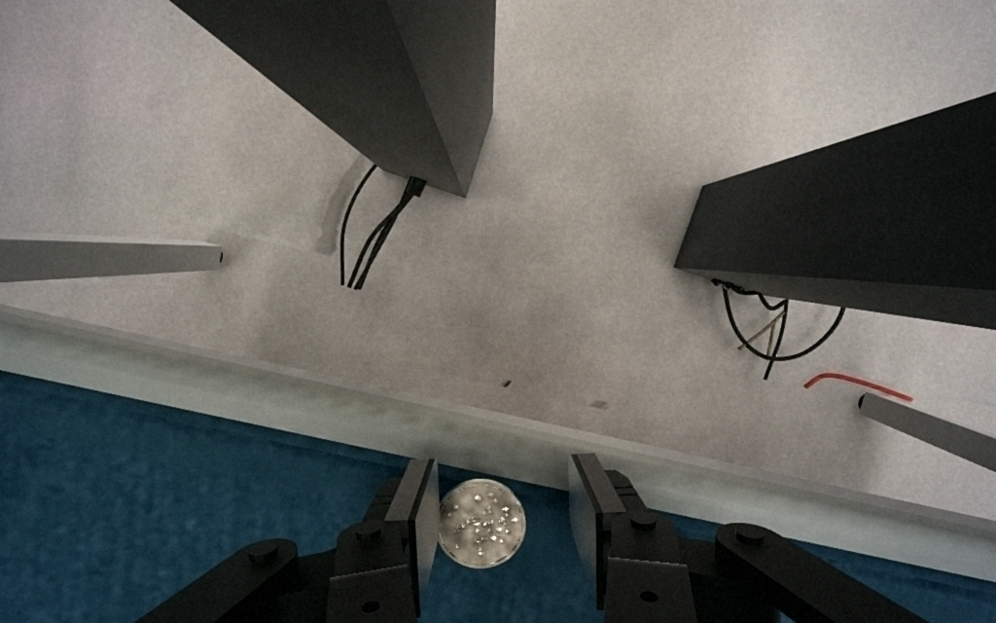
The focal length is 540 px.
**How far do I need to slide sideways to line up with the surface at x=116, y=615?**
The horizontal offset in the image from the tool tip to the surface at x=116, y=615 is 4.4 inches left.

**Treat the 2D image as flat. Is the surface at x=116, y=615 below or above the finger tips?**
In the 2D image, the surface at x=116, y=615 is below the finger tips.

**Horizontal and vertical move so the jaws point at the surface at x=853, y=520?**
Relative to where the gripper currently aims, the surface at x=853, y=520 lies 4.2 inches right and 0.6 inches down.

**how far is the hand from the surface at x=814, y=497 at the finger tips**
The surface at x=814, y=497 lies roughly 4.0 inches from the fingertips.

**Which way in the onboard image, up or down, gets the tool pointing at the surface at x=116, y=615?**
Per the wrist feed, pointing the jaws at the surface at x=116, y=615 needs a move down.

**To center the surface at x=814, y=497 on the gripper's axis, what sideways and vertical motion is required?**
To line the gripper up with the surface at x=814, y=497 in its own frame, it should move 3.9 inches right and 0.4 inches down.

